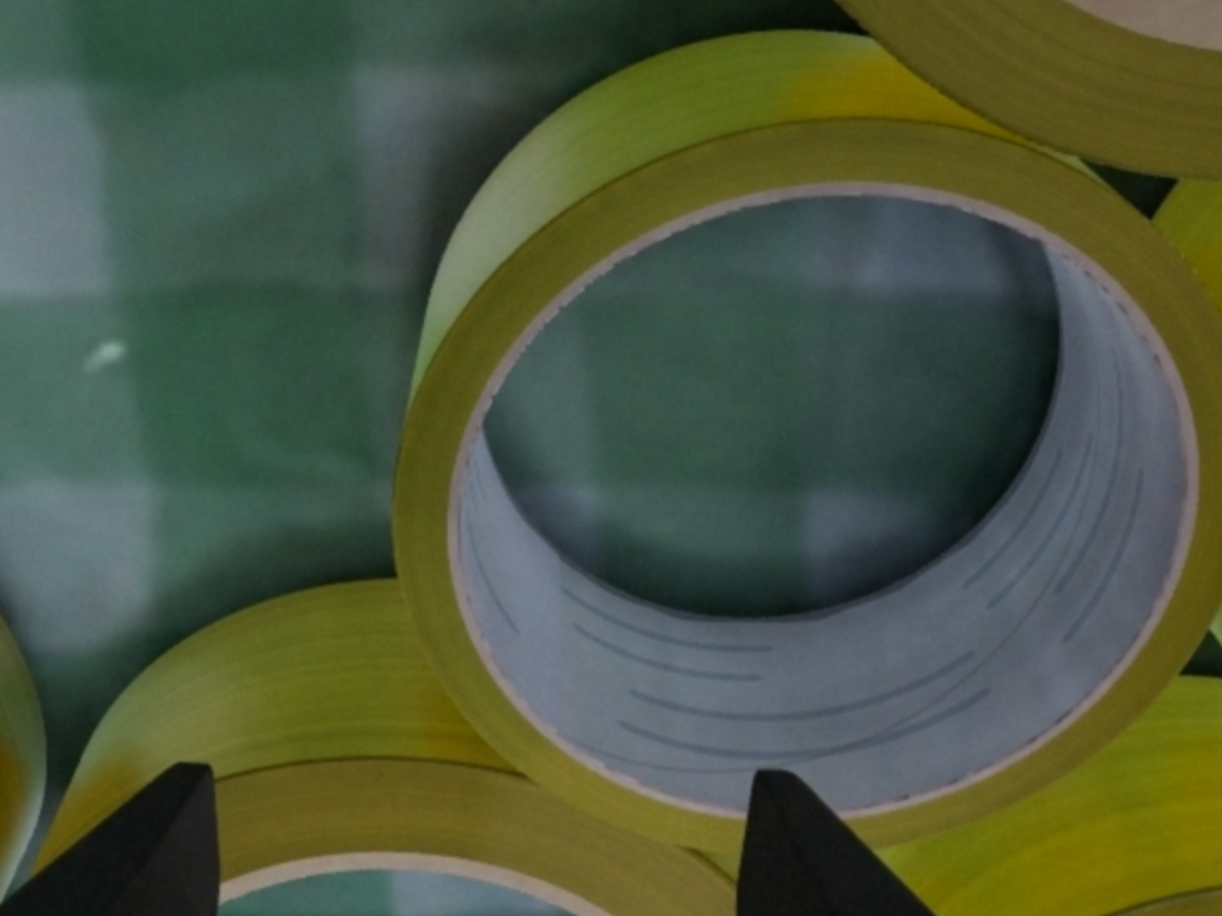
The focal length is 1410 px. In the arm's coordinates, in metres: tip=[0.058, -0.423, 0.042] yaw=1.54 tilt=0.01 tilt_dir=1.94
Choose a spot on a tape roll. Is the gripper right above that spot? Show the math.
Tape roll: at (868, 729)
Where the gripper would land: (506, 381)
Offset right in the image ≈ 0.048 m
Offset up in the image ≈ -0.033 m
Image right, in the arm's axes = (cos(yaw), sin(yaw)) = (cos(1.54), sin(1.54)) = (0.031, 1.000)
Image up, in the arm's axes = (-sin(yaw), cos(yaw)) = (-1.000, 0.031)
Move = offset right × image right + offset up × image up = 0.048 × (0.031, 1.000) + (-0.033) × (-1.000, 0.031) = (0.034, 0.047) m
New position = tip + move = (0.058, -0.423) + (0.034, 0.047) = (0.092, -0.376) m
Distance to move = √(0.034² + 0.047²) = 0.058 m
Lined up (within 0.02 m)? 0.058 ≥ 0.02, so no
